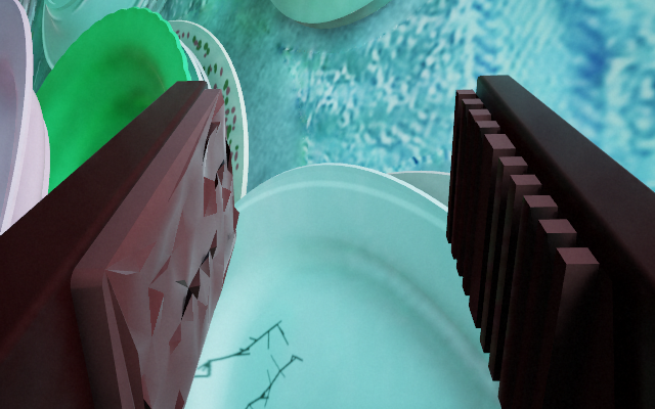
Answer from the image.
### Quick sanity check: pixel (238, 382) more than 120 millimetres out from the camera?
yes

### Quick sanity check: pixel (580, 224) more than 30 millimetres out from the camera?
yes

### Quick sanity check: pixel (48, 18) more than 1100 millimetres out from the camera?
no

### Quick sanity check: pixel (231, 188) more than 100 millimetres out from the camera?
no

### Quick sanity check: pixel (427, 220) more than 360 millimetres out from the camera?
no

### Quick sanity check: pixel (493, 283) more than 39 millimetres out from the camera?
yes

